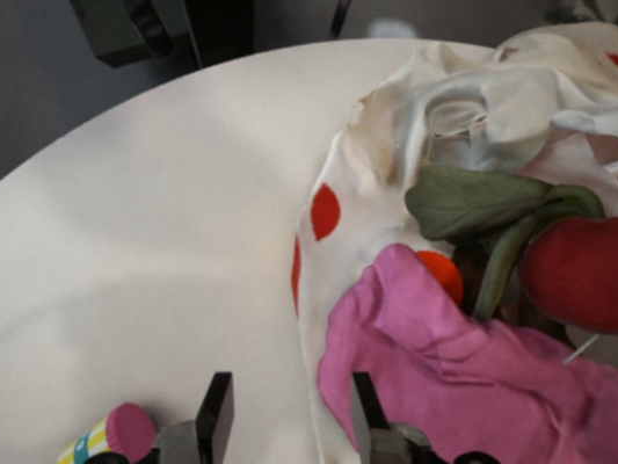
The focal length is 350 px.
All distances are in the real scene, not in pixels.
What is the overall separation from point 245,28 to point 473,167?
1.368ft

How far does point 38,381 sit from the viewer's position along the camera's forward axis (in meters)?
0.251

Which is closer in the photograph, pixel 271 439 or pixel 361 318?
pixel 361 318

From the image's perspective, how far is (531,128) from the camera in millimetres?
202

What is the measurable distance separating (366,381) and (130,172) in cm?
24.0

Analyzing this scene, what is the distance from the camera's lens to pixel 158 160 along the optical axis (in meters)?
0.276

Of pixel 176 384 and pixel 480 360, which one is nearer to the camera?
pixel 480 360

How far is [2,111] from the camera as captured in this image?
969 mm

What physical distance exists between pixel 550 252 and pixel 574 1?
1.589 metres

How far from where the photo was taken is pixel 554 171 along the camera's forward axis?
0.230 metres

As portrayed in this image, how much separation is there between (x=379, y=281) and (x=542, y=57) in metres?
0.194

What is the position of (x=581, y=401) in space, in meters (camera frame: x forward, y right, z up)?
(0.215, 0.164, -0.103)

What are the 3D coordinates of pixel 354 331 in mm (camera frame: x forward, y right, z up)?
(230, 30, -66)

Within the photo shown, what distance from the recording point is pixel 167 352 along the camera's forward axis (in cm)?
26.5

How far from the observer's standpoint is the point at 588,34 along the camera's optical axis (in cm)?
27.4

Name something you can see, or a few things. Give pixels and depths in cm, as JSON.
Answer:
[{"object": "dark red toy", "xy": [615, 276], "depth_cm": 17.3}]

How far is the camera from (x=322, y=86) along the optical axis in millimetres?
301

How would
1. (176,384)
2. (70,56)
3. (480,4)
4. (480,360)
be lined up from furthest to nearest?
(480,4) > (70,56) > (176,384) > (480,360)
